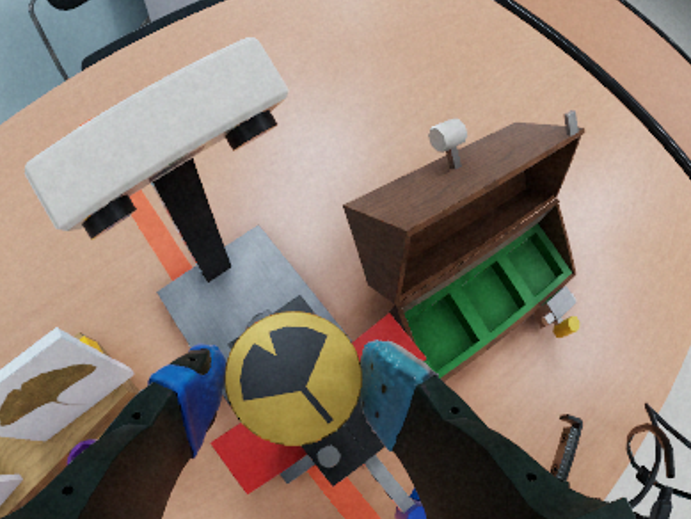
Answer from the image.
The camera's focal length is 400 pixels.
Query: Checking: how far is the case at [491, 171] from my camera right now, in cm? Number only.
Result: 22.9
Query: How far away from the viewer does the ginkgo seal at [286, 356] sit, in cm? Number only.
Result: 11.3
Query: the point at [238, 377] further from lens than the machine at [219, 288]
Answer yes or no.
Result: No.
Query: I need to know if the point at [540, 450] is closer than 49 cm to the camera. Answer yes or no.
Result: Yes.
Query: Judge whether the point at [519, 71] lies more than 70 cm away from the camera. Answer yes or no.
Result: No.
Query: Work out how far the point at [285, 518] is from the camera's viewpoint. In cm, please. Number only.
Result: 23.9
